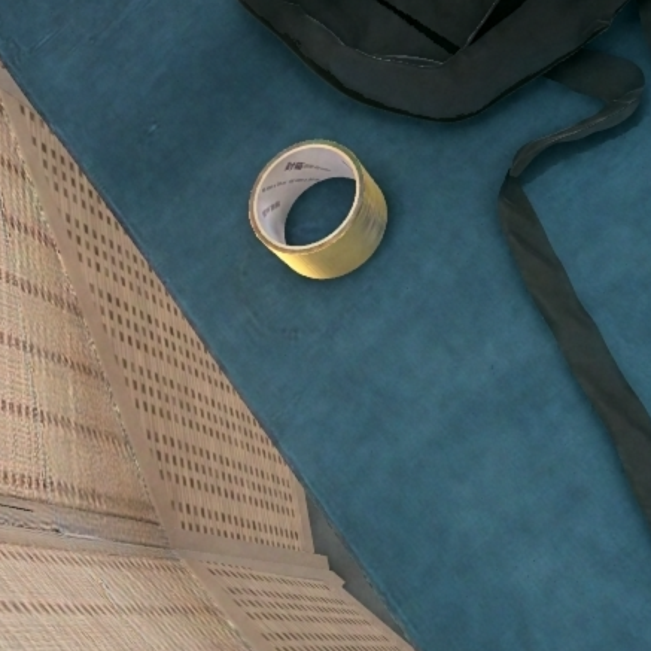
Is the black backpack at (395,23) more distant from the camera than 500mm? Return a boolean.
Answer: true
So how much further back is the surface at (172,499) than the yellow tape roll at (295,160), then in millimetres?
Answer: 353mm
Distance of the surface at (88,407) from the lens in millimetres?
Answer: 931mm
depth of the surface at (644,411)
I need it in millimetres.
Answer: 568mm
